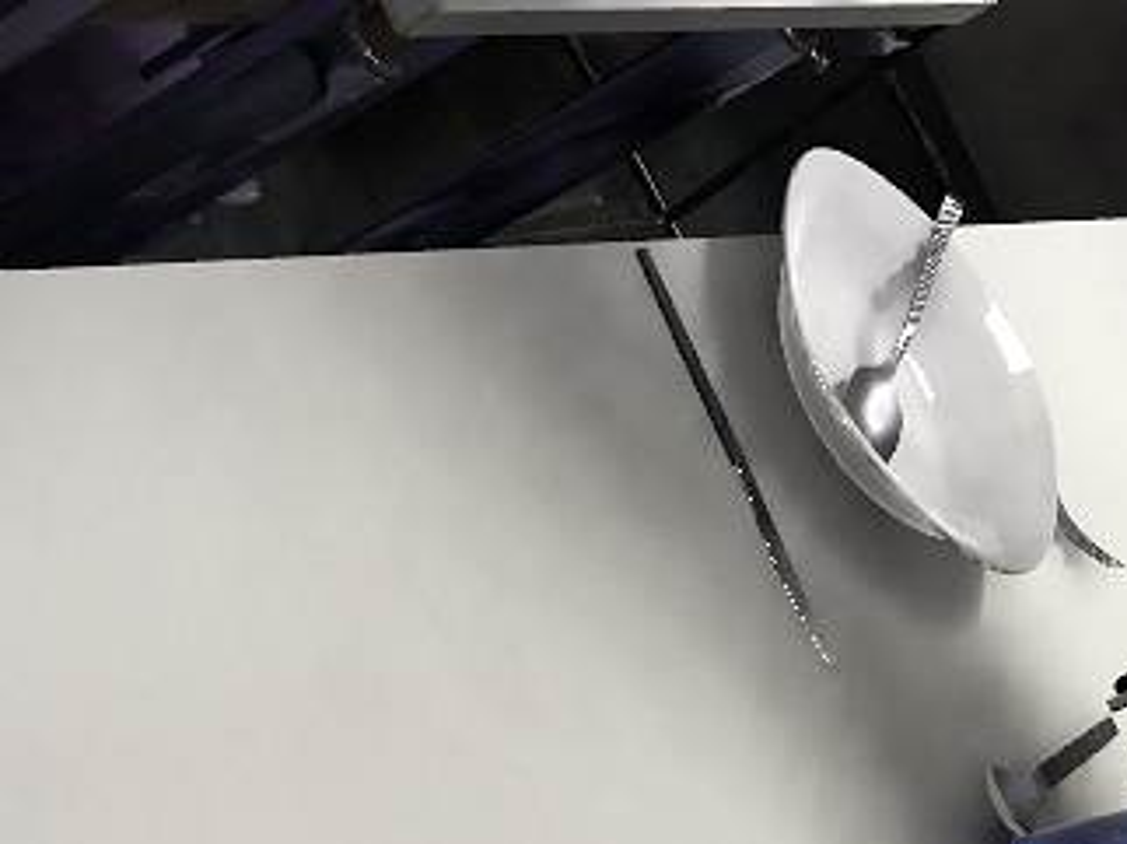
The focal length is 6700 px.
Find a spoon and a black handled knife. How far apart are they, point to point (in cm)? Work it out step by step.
Spoon: at (1055, 772), depth ≈ 318.5 cm
Black handled knife: at (782, 572), depth ≈ 305.9 cm
Gap across the image ≈ 15.9 cm
Depth gap = 318.5 - 305.9 = 12.6 cm
Distance = √(gap across the image² + depth gap²) = √(15.9² + 12.6²) = 20.3 cm
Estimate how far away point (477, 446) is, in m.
2.88
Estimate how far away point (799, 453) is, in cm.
313.5
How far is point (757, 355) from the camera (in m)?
3.15
